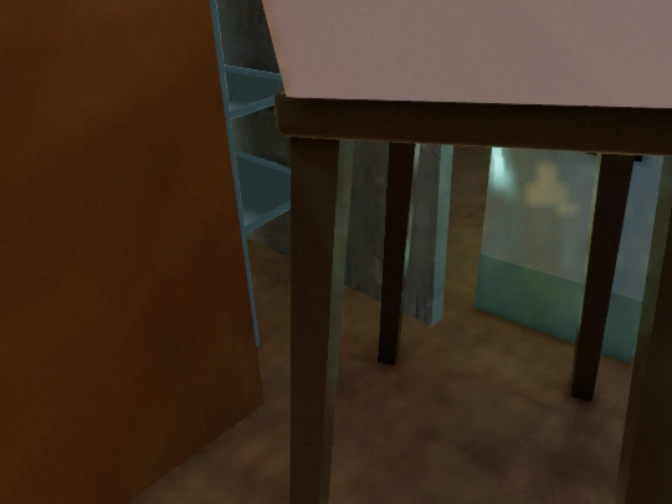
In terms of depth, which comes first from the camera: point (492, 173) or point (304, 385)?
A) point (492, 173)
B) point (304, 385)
B
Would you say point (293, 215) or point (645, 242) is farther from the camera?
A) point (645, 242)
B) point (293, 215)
A
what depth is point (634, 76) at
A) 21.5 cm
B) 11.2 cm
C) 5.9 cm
A
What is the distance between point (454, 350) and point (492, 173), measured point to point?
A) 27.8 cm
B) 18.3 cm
A
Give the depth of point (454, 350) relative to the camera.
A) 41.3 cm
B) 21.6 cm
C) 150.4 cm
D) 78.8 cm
D
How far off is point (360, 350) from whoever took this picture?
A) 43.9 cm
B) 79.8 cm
B
